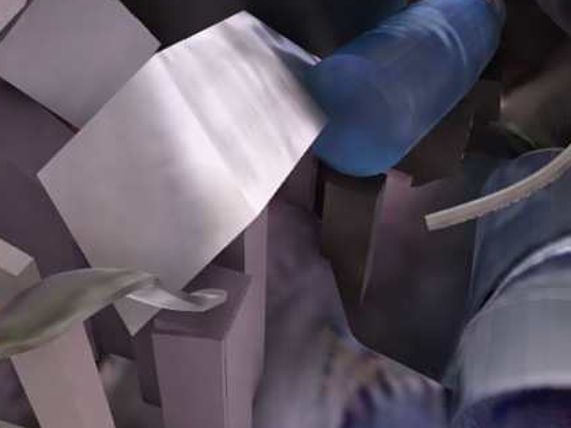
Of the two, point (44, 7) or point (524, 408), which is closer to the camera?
point (44, 7)

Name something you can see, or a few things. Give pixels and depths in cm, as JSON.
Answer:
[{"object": "grey spoon", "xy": [65, 299], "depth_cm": 12.6}, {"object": "small grey bottle", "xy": [545, 258], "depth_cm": 24.0}, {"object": "blue bottle", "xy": [454, 33], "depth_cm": 26.5}]

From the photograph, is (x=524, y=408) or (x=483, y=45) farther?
(x=483, y=45)

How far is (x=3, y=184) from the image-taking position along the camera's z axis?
0.636ft

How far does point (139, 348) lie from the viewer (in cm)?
21.2

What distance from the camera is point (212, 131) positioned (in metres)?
0.172

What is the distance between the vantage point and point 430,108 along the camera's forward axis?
0.242m

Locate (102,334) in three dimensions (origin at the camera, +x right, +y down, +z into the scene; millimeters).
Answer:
(-46, 31, 235)

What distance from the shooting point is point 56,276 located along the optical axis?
0.135 meters

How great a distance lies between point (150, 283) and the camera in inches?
5.51

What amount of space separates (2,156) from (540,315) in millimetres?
131

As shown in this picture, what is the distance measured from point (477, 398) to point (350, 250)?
59mm

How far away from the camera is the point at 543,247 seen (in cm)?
24.3

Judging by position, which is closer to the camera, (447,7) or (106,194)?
(106,194)

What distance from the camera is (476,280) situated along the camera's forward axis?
0.256 m

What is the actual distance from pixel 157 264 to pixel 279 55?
91mm

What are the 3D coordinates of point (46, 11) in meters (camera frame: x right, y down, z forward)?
(-0.049, -0.041, 0.192)
